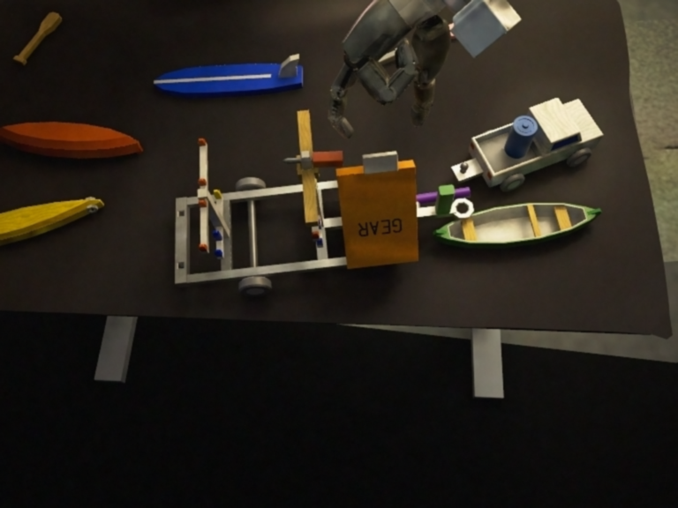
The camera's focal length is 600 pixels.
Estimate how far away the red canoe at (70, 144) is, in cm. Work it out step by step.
Physical span: about 5.5 cm
Edges: (70, 157), (72, 123)
Span in pixels = sqrt((72 - 70)^2 + (157 - 123)^2) = 34 px
Distance from the camera = focal length * physical span / span in pixels = 600 * 5.5 / 34 = 97.1 cm
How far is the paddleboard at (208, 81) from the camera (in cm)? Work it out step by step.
Physical span: about 24.1 cm
Edges: (154, 84), (302, 77)
Span in pixels = sqrt((302 - 154)^2 + (84 - 77)^2) = 148 px
Distance from the camera = focal length * physical span / span in pixels = 600 * 24.1 / 148 = 97.7 cm
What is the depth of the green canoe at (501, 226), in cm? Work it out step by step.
Physical span: about 23.1 cm
Edges: (433, 236), (599, 214)
Span in pixels = sqrt((599 - 433)^2 + (236 - 214)^2) = 167 px
Distance from the camera = focal length * physical span / span in pixels = 600 * 23.1 / 167 = 83.0 cm
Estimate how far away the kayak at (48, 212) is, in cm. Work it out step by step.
Physical span: about 3.8 cm
Edges: (46, 203), (53, 229)
Span in pixels = sqrt((53 - 46)^2 + (229 - 203)^2) = 27 px
Distance from the camera = focal length * physical span / span in pixels = 600 * 3.8 / 27 = 84.4 cm
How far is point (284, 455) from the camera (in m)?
1.464
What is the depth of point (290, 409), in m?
1.506
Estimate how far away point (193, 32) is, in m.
1.037
